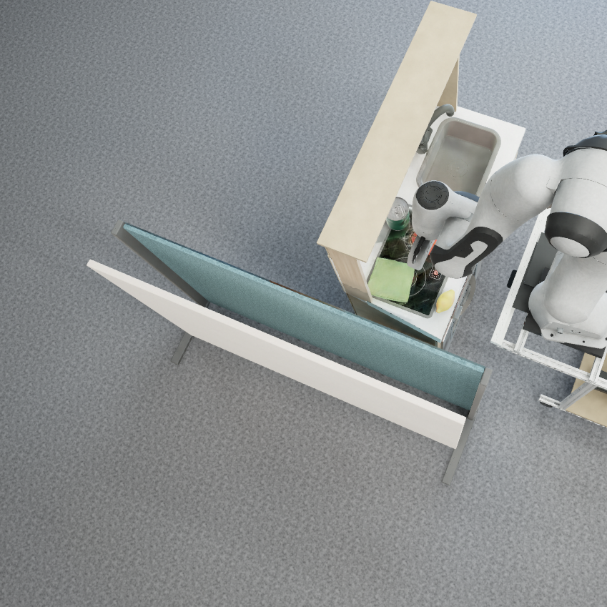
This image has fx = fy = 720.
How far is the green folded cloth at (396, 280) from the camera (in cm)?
191.4
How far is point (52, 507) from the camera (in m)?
2.417
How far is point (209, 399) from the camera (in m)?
2.490
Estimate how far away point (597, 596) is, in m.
2.175
